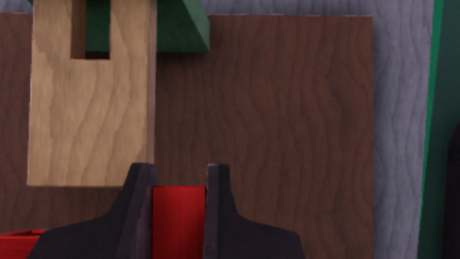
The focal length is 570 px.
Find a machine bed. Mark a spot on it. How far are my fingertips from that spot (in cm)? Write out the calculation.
Where the fingertips would meet: at (183, 197), depth ≈ 12.7 cm
Machine bed: at (117, 105), depth ≈ 16.1 cm
Ahead = object depth - fingertip depth = 16.1 - 12.7 = 3.4 cm
Right of the fingertips ≈ -2.1 cm
Down from the fingertips ≈ -2.3 cm
Total distance = √(ahead² + right² + down²) = √(3.4² + (-2.1)² + (-2.3)²) = 4.6 cm
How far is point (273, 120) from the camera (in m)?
0.261
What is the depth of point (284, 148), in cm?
26.1
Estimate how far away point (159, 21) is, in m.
0.207
